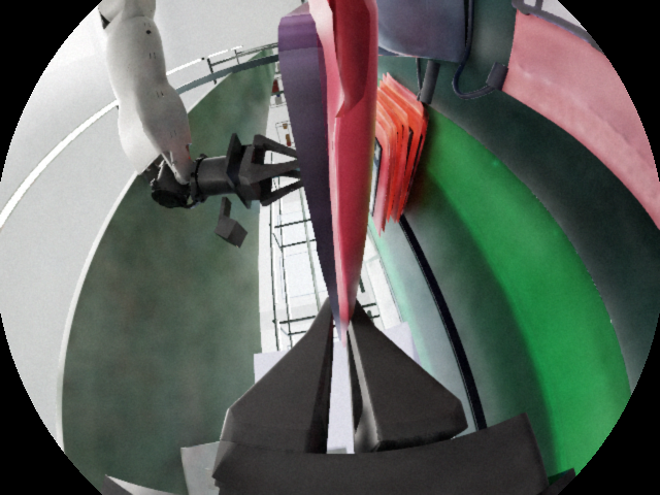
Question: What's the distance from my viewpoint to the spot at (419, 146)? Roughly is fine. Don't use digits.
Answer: thirty-seven centimetres

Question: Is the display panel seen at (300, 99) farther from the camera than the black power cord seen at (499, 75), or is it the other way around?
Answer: the black power cord

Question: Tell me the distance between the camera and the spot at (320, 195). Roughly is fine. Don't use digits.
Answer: three centimetres

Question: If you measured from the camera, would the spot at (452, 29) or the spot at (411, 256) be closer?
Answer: the spot at (452, 29)

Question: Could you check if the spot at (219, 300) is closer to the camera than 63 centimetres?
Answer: yes

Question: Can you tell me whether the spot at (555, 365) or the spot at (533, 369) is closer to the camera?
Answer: the spot at (555, 365)

